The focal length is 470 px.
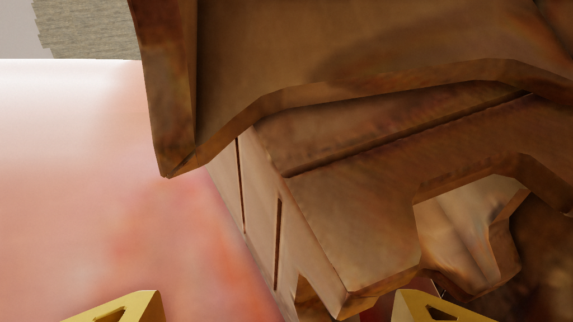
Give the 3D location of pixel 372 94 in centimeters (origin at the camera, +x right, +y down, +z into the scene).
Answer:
(1.5, -1.2, 8.4)

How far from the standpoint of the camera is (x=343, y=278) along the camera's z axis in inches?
2.72

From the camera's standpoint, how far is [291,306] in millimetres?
109

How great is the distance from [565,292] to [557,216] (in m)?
0.019

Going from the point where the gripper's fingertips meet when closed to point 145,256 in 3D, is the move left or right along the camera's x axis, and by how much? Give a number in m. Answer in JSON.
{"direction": "left", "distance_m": 0.037}

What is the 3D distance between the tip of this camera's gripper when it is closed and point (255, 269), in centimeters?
3.0

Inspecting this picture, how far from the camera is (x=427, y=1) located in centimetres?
8.7

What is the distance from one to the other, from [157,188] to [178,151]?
8.0 cm

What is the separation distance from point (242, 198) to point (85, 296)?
0.046 metres

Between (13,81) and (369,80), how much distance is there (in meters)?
0.176

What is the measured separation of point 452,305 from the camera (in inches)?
3.63

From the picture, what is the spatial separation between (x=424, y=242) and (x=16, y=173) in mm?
123

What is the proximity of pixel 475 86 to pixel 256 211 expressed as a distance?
0.052m

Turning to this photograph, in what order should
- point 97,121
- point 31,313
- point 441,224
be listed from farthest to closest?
point 97,121, point 441,224, point 31,313

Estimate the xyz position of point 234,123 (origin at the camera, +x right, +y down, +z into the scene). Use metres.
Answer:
(-0.008, -0.006, 0.076)

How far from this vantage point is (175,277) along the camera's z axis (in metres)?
0.126

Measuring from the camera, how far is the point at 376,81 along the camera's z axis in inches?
3.20

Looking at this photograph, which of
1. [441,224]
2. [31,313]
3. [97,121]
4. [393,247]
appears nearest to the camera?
[393,247]

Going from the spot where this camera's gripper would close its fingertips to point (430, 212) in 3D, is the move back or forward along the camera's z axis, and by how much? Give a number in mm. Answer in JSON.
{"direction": "forward", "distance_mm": 34}

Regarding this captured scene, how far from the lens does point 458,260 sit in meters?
0.128

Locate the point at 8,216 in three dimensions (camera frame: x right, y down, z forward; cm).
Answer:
(-7.7, 1.5, 13.0)

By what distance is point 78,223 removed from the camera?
0.132m

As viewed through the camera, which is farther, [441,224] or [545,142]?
[441,224]

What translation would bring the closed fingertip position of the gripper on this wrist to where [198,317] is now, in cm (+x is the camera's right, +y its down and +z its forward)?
(-2.1, 0.9, 1.6)

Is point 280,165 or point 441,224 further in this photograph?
point 441,224

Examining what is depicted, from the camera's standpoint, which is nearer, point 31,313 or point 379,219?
point 379,219

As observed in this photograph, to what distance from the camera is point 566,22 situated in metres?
0.082
